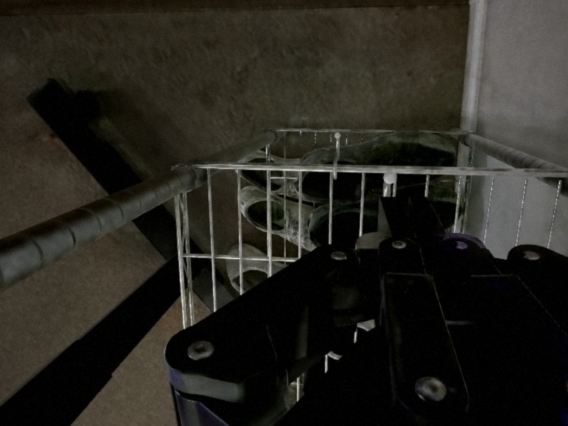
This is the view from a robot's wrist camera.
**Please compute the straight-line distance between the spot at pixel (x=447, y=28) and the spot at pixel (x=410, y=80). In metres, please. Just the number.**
0.126

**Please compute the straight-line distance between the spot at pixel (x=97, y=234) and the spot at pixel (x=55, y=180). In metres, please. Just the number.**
0.945

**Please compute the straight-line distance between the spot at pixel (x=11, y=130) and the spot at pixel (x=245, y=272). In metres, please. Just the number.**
0.657

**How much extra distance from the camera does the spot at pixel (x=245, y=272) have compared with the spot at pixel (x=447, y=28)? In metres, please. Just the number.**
0.191

